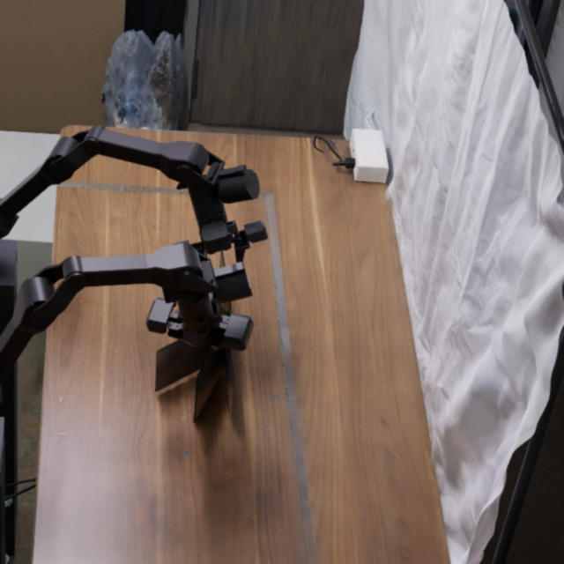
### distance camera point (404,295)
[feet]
11.2 feet

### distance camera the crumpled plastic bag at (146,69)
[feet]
15.7 feet

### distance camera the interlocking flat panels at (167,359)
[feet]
10.2 feet

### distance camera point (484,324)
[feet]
9.2 feet

